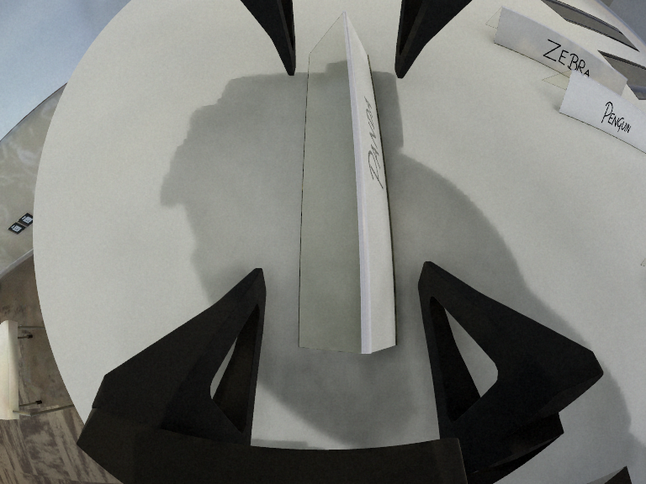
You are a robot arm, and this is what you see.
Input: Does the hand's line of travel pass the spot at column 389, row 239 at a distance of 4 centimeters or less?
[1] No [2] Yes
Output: 2
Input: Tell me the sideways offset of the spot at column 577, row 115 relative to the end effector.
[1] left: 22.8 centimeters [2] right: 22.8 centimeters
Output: 2
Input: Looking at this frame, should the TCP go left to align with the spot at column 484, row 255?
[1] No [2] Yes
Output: 1
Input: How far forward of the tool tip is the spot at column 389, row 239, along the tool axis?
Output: 2.4 centimeters.
